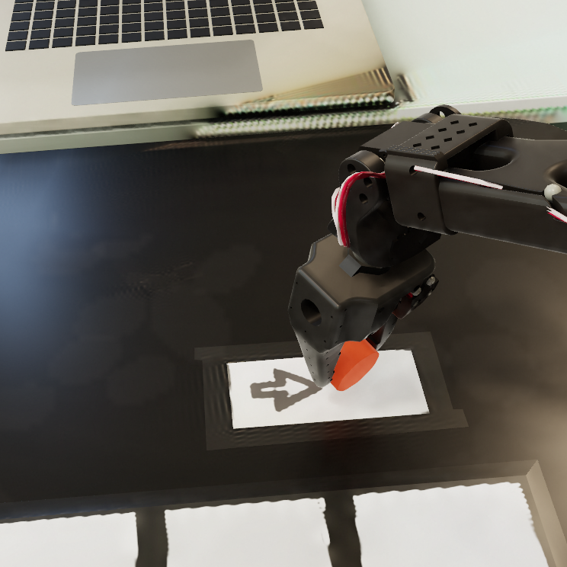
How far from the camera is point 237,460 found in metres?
0.59

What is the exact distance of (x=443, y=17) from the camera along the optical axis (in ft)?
3.19

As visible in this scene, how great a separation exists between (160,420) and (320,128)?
32.7 centimetres

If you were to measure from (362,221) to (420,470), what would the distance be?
16.6 centimetres

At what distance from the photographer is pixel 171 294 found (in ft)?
2.29

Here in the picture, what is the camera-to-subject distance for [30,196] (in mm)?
790

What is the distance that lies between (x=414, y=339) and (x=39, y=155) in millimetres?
346

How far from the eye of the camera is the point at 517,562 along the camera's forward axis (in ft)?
1.75

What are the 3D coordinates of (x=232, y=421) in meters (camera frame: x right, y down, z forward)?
(-0.029, 0.078, 0.611)

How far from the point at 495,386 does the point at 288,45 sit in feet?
1.32

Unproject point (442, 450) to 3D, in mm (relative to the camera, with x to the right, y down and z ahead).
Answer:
(87, 91, 591)

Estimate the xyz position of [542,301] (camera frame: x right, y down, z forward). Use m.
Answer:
(0.164, 0.011, 0.685)

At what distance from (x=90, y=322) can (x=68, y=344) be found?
0.02m

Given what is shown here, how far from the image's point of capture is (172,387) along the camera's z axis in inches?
24.95

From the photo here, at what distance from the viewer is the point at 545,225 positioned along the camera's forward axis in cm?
40.2

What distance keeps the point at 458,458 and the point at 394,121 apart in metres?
0.35

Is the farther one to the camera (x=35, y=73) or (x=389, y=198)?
(x=35, y=73)

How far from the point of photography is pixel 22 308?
0.69 metres

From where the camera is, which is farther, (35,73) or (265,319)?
(35,73)

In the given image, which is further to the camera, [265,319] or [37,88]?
[37,88]

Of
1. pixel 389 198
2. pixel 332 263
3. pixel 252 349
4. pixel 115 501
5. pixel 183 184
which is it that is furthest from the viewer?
pixel 183 184

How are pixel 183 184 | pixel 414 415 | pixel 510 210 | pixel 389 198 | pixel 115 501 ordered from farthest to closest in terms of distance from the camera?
pixel 183 184 → pixel 414 415 → pixel 115 501 → pixel 389 198 → pixel 510 210

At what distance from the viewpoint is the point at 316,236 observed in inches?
29.27
